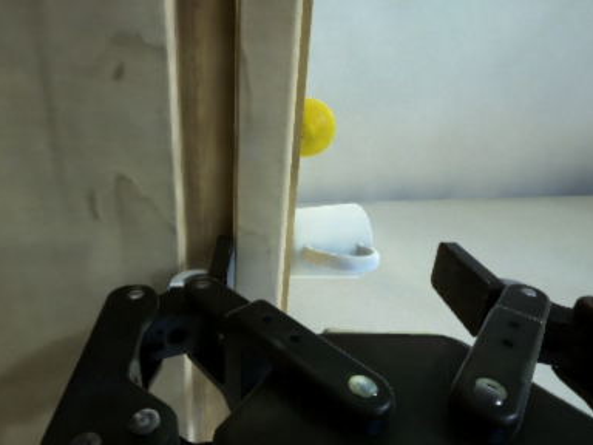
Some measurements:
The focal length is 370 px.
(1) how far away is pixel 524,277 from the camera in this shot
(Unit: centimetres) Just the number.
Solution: 84.0
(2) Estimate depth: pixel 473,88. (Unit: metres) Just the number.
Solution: 1.197
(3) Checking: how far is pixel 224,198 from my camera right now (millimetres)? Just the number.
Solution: 148
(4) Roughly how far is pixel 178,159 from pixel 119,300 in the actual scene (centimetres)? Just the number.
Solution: 5.7
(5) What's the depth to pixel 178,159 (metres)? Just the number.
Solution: 0.132
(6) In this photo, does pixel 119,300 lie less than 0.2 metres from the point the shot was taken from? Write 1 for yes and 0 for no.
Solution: 1
